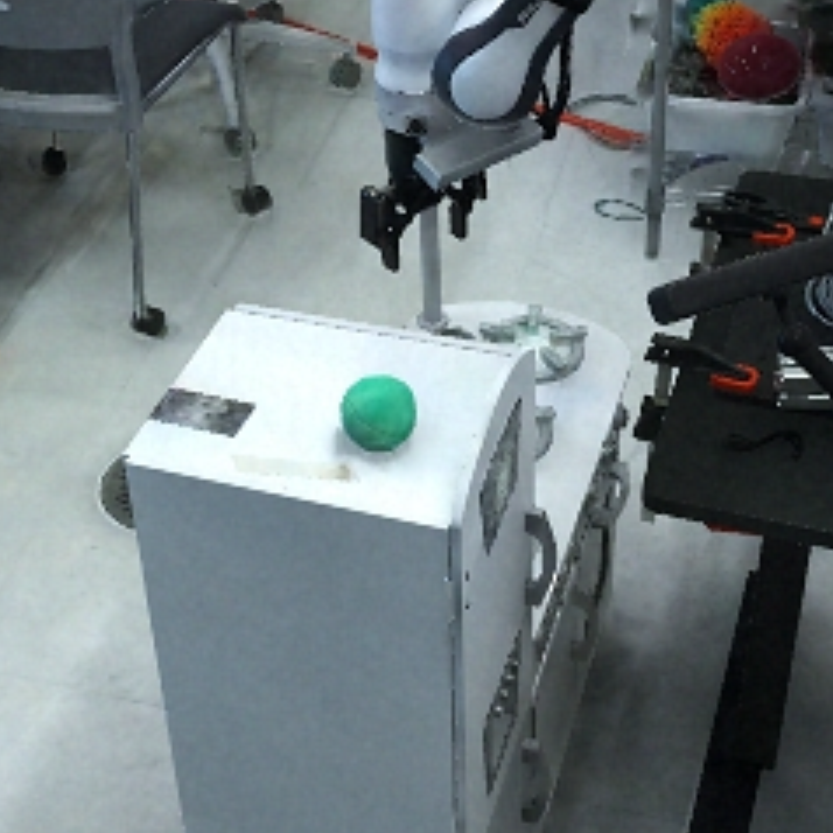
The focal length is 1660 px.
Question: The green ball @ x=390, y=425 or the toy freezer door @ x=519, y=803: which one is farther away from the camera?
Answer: The toy freezer door

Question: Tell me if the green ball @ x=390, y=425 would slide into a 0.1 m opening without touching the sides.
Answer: Yes

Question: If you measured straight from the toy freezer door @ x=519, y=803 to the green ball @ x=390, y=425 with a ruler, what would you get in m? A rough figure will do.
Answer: 0.6 m

